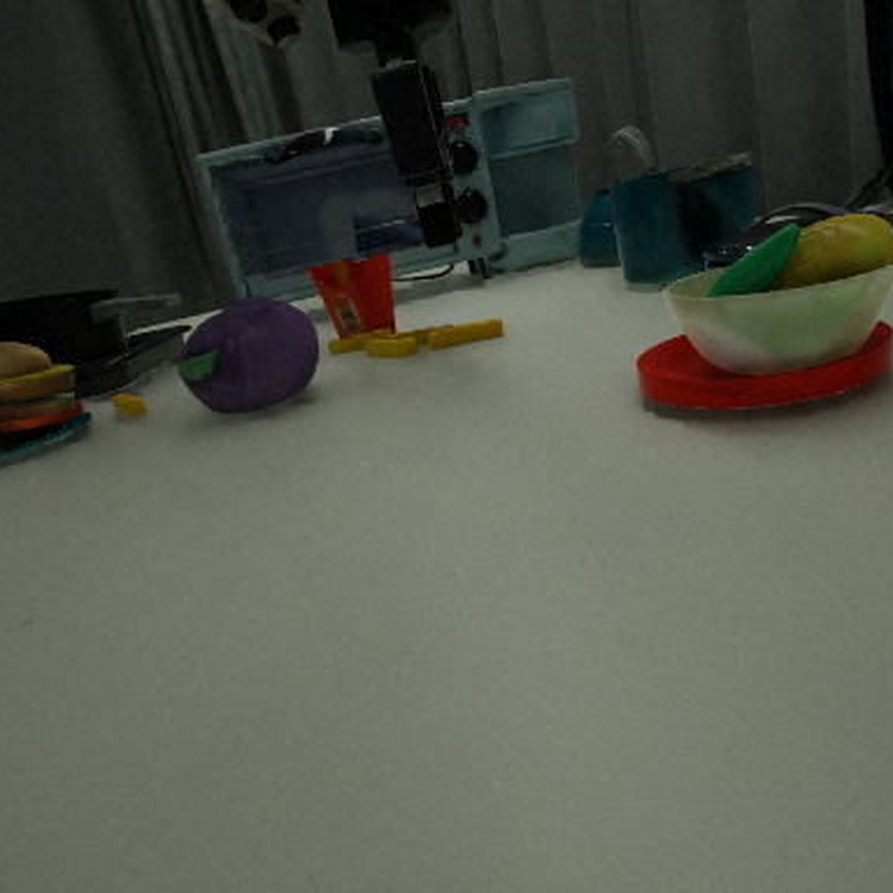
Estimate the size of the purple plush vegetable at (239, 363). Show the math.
True size ≈ 8.4 cm
Edge pixels: (190, 392), (311, 321)
Apparent size = √((311 − 190)² + (392 − 321)²) = 140 px
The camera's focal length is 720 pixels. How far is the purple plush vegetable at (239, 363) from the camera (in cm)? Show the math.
Depth = focal length × true size ÷ apparent size = 720 × 8.4 ÷ 140 = 43.2 cm
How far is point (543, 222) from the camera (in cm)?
98.1
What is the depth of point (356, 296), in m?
0.580
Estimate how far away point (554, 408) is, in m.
0.318
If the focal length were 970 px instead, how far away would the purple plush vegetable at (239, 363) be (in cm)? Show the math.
Depth = focal length × true size ÷ apparent size = 970 × 8.4 ÷ 140 = 58.2 cm
